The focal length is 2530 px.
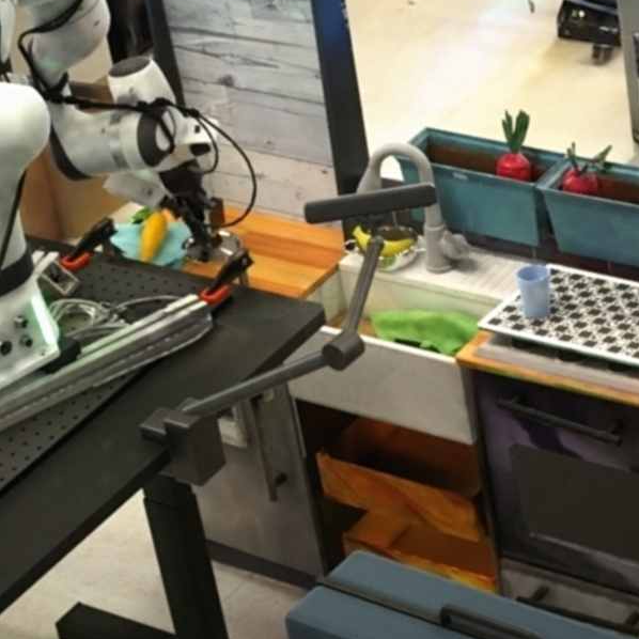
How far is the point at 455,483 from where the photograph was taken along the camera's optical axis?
157.88 inches

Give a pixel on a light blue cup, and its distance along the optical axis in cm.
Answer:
[540,280], 360.7 cm

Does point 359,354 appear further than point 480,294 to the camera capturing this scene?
No

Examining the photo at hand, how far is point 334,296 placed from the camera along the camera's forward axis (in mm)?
3978

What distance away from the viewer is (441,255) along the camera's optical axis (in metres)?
3.876

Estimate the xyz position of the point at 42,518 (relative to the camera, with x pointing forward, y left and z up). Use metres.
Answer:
(3.230, 0.354, -0.254)

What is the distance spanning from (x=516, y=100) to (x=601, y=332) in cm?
209.8

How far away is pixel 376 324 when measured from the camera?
12.757 ft

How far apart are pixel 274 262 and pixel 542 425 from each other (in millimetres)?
566

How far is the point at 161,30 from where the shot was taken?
4.041m

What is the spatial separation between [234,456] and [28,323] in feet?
2.652

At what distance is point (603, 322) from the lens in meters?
3.612

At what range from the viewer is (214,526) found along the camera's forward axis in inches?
167.67

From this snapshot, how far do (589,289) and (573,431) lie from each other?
0.235 metres

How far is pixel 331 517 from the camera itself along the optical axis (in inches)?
161.23

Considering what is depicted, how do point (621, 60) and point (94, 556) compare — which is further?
point (621, 60)

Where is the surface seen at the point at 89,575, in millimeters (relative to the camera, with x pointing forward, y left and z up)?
(4350, 395, -439)

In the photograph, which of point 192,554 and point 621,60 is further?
point 621,60
